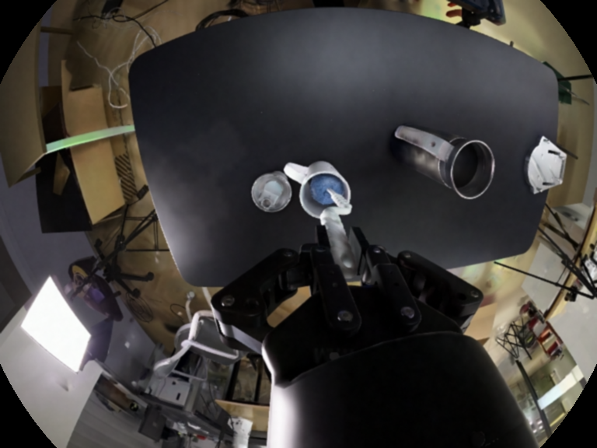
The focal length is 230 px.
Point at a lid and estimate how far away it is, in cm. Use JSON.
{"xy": [270, 195], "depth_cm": 49.9}
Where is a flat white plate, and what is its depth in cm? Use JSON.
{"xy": [542, 161], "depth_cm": 38.9}
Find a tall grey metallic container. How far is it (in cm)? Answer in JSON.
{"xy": [461, 158], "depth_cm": 31.1}
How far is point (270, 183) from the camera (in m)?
0.486
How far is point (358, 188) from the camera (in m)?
0.495
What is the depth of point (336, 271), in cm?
10.2
